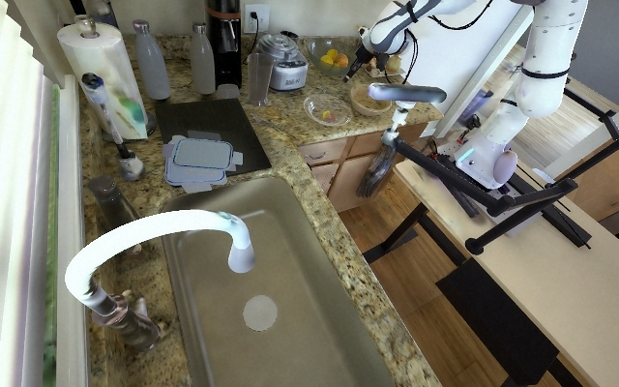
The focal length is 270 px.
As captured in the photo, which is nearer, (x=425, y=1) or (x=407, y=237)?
(x=425, y=1)

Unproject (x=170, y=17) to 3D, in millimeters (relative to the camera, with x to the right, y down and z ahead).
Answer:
(-581, -735, 1119)

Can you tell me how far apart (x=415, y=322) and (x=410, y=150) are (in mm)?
1434

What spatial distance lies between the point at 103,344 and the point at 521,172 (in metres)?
1.593

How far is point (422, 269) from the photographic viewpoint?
189.4cm

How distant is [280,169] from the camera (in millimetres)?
954

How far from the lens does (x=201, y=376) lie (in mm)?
675

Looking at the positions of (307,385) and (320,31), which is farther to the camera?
(320,31)

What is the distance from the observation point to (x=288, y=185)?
0.946 m

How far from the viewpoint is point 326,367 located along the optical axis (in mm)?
820

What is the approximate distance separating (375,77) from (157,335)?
1.538m

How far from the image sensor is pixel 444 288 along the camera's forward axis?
1.193m

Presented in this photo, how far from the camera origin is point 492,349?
1080 millimetres

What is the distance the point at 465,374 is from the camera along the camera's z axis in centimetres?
153.0

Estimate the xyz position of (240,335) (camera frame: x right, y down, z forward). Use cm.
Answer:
(-21.4, 43.8, 82.6)

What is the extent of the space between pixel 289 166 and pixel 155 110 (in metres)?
0.532

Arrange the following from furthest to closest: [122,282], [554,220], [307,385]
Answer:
[554,220] → [307,385] → [122,282]
